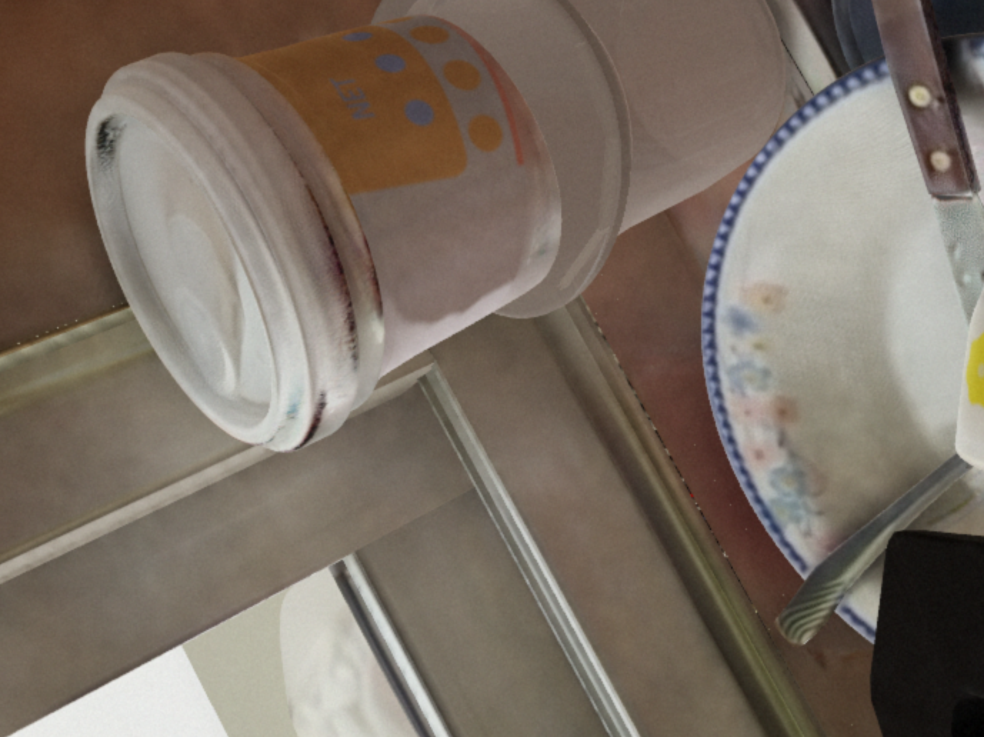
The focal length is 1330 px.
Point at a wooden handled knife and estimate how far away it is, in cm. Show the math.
Position in the image: (951, 170)
Endpoints: (901, 110), (955, 94)
Span in the image = √((955 − 901)² + (110 − 94)²) = 56 px
Physical span ≈ 1.6 cm
Distance from the camera = focal length × physical span / span in the image = 1330 × 1.6 / 56 = 38.0 cm
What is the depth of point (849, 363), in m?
0.49
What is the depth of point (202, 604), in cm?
52.1
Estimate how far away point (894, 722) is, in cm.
9.8
